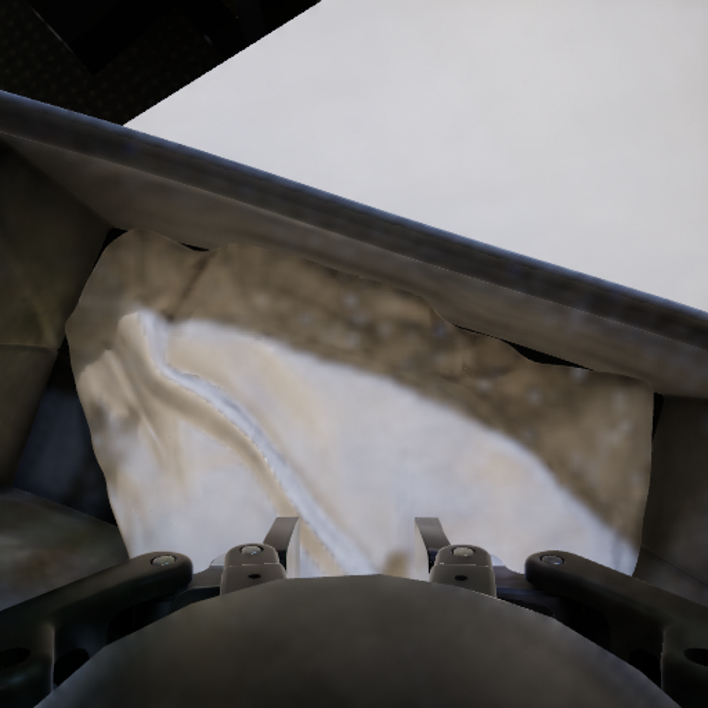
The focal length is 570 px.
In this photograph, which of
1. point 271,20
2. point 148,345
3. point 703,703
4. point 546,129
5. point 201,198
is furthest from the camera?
point 271,20

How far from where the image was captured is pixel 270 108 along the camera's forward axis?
0.280m

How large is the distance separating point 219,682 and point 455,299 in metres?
0.189

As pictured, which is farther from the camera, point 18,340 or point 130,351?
point 18,340

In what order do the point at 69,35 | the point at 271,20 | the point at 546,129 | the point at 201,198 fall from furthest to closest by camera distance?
1. the point at 69,35
2. the point at 271,20
3. the point at 546,129
4. the point at 201,198

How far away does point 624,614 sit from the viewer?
0.337 feet

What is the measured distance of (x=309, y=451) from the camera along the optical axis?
0.203 metres

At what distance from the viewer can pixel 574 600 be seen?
119 mm

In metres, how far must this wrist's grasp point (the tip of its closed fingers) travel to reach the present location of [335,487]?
0.028

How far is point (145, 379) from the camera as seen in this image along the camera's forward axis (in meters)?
0.214

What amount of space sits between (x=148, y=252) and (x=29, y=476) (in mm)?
128

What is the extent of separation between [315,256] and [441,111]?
119mm

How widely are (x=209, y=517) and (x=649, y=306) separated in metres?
0.163

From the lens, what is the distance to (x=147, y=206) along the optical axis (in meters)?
0.214

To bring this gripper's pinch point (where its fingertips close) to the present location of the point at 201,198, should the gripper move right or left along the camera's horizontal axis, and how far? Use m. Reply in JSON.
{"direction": "left", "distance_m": 0.049}

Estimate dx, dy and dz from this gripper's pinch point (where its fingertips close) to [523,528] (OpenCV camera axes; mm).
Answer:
(62, 5, 37)

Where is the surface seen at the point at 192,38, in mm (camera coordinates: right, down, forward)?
(-310, -608, 1104)

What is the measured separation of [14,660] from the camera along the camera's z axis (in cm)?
8.4

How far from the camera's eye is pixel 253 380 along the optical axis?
202 millimetres

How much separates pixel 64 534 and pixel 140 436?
0.166 feet

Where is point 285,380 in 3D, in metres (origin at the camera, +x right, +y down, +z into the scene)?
(-0.024, 0.009, 0.199)

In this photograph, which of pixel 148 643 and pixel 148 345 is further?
pixel 148 345

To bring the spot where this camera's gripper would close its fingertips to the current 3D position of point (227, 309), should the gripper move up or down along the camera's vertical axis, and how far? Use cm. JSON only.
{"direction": "up", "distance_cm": 7.6}

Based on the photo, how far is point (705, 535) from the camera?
0.697ft

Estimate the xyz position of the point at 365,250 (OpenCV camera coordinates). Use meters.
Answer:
(0.004, -0.032, 0.178)

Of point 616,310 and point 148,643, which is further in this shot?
point 616,310

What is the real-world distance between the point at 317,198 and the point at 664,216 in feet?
0.683
